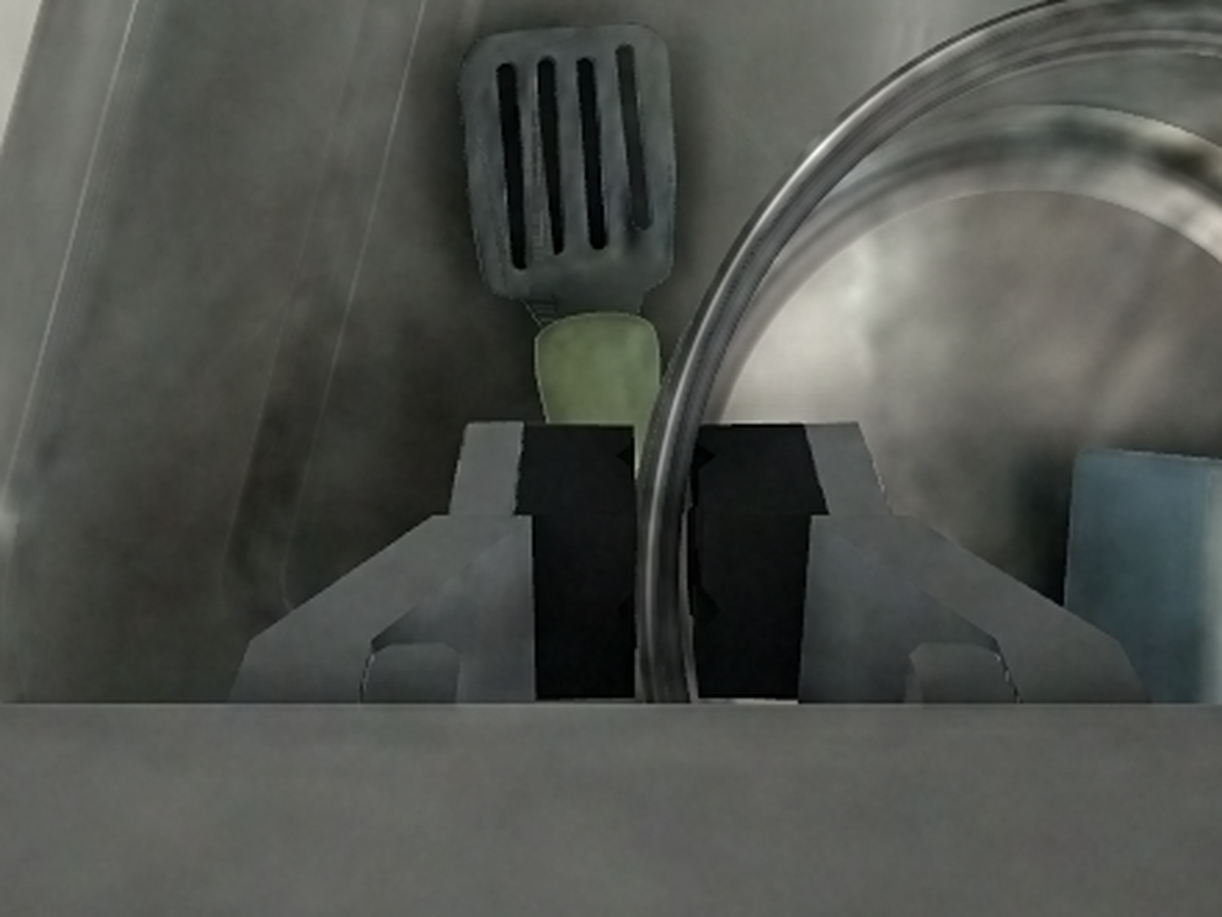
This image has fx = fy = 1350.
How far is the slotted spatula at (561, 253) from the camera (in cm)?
20.8
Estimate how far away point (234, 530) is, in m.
0.20
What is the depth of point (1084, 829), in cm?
6.2
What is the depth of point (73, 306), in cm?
13.9
